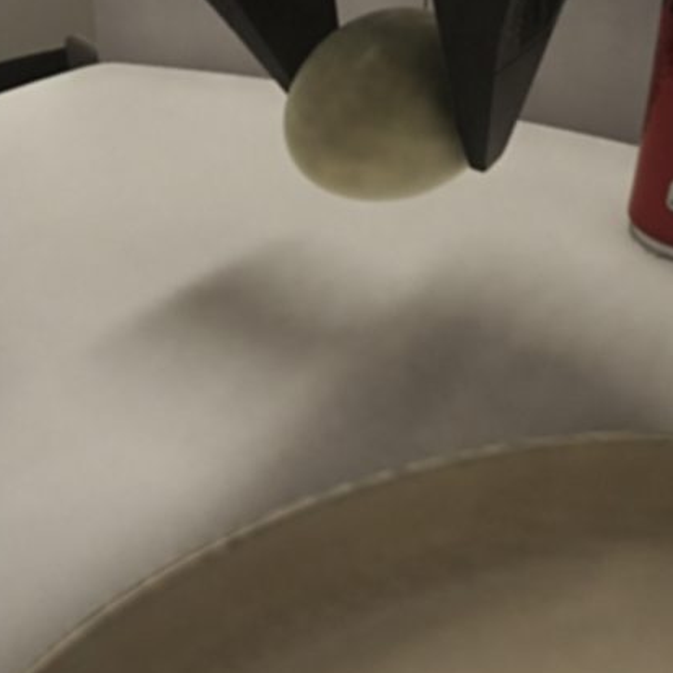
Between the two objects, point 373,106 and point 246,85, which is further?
point 246,85

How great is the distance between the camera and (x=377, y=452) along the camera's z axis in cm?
14.7

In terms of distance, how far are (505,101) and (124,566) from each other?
0.13 metres

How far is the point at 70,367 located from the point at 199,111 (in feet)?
0.90

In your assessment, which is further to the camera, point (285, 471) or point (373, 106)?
point (285, 471)

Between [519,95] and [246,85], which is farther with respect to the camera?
[246,85]

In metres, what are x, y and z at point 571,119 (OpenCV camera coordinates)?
(0.152, -0.140, 0.348)

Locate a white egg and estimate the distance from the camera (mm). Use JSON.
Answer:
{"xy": [373, 124], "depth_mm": 114}

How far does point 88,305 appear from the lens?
0.661ft

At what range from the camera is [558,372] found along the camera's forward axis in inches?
6.53

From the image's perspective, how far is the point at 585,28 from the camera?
0.31 meters

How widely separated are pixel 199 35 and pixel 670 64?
435 mm

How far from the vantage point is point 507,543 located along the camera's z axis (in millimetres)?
109

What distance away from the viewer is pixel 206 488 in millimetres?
139

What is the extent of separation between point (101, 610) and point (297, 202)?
0.21 m

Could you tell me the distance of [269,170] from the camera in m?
0.30

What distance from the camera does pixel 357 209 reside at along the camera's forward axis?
0.841 feet

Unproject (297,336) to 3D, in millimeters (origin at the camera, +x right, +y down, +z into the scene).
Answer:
(-12, 0, 185)
